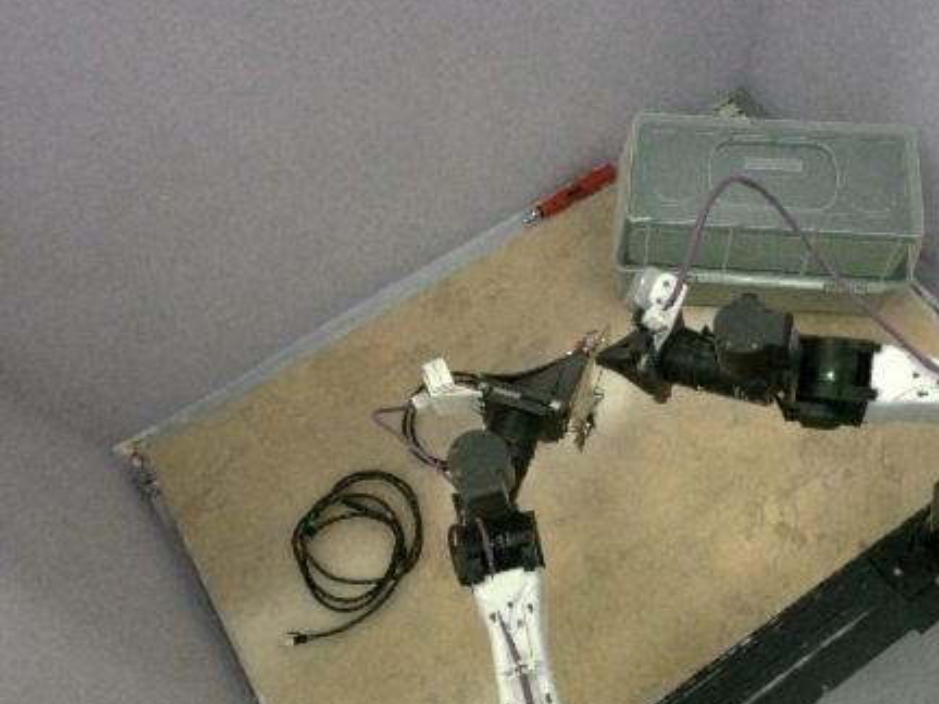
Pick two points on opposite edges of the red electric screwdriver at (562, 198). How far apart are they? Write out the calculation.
Real size: about 17.9 cm
Opposite edges: (524, 222), (614, 168)
Apparent size = sqrt((614 - 524)^2 + (222 - 168)^2) = 105 px
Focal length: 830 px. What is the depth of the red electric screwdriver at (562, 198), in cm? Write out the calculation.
Distance from the camera = focal length * real size / apparent size = 830 * 17.9 / 105 = 141.5 cm
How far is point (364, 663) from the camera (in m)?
1.102
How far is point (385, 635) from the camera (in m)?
1.115
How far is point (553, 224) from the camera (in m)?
1.362
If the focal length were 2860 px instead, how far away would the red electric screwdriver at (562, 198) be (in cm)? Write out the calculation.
Distance from the camera = focal length * real size / apparent size = 2860 * 17.9 / 105 = 487.6 cm
